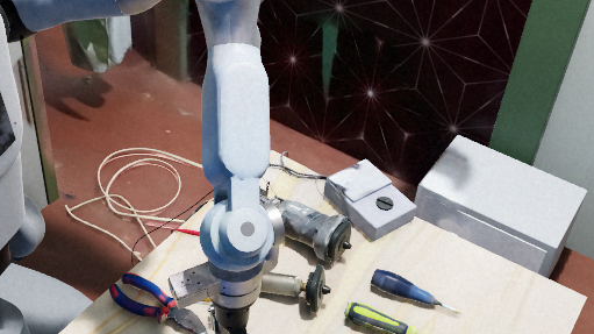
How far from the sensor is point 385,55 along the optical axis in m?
2.194

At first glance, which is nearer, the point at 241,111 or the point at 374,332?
the point at 241,111

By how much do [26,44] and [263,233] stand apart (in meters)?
1.096

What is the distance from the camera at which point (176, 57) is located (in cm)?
263.6

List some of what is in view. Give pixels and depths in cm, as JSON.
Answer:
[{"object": "blue handled screwdriver", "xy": [393, 282], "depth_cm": 141.4}, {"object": "rotor", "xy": [270, 285], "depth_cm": 139.2}, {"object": "grey box", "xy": [378, 193], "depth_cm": 156.6}]

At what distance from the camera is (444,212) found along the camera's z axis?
2.014 metres

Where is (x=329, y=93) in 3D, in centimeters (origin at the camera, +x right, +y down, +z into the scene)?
(9.4, -21.2, 237.8)

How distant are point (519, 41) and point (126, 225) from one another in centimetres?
110.8

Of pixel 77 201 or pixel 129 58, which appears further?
pixel 129 58

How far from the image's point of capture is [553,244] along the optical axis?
1.897 meters

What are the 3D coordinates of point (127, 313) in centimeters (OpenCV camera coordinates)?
(-27.9, 24.1, 136.4)

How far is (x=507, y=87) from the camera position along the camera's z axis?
2.035 m

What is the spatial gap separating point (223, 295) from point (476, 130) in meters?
1.238

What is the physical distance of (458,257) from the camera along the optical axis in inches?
59.57

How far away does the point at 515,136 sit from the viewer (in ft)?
6.891

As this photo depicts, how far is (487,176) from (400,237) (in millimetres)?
601

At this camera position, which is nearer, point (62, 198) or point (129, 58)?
point (62, 198)

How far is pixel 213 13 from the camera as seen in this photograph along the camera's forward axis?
42.31 inches
